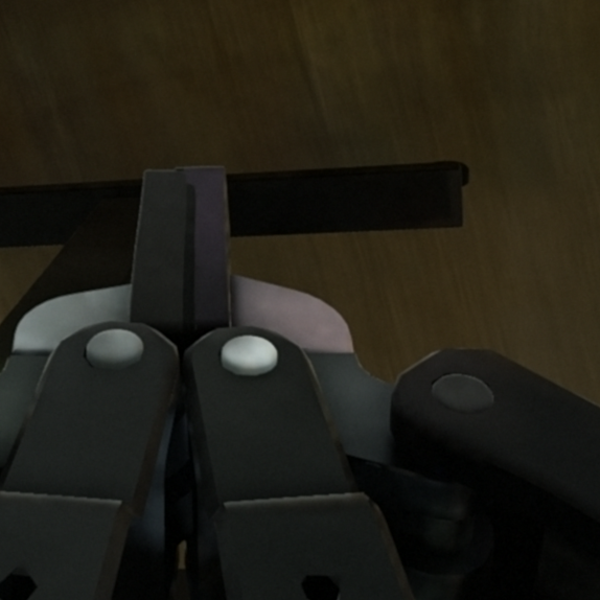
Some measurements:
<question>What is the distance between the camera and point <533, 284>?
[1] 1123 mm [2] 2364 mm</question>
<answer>[1]</answer>
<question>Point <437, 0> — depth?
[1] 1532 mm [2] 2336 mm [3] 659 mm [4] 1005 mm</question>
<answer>[4]</answer>
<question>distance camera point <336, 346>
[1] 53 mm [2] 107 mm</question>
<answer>[2]</answer>
